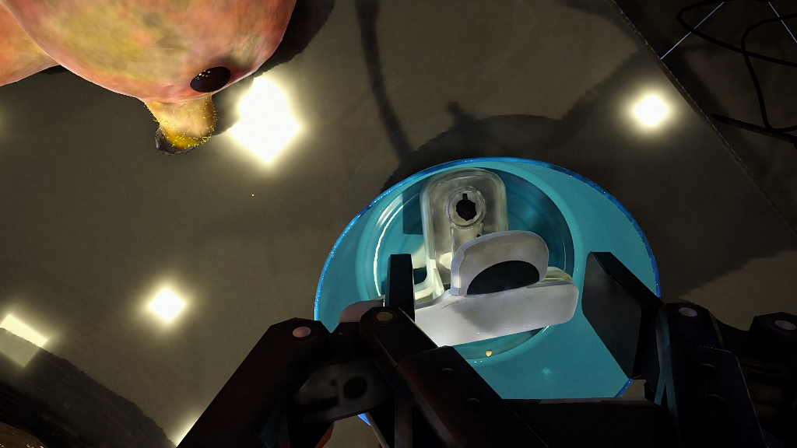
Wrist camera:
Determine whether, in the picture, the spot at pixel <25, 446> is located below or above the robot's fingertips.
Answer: Below.
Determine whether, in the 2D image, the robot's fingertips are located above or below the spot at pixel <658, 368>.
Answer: Above.
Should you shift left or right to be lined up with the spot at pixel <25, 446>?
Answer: Left.
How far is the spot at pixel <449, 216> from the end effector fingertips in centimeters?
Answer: 3.6 centimeters.
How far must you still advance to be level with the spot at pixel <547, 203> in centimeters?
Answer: 4.8 centimeters.
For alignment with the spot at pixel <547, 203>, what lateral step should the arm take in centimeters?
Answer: 3.0 centimeters to the right.
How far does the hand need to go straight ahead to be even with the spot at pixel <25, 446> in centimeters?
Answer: 3.5 centimeters.
